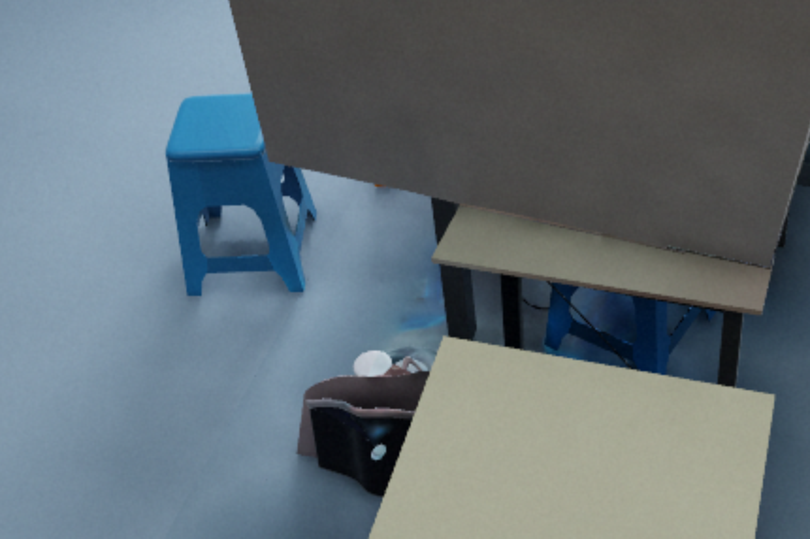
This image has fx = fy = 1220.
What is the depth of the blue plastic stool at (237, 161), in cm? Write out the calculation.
Actual span ≈ 46.5 cm
Opposite edges: (227, 94), (254, 271)
Span in pixels = sqrt((254 - 227)^2 + (271 - 94)^2) = 179 px
Depth = focal length * actual span / span in pixels = 1220 * 46.5 / 179 = 316.9 cm
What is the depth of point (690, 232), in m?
2.18
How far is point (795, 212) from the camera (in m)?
3.32
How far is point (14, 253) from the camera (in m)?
3.43
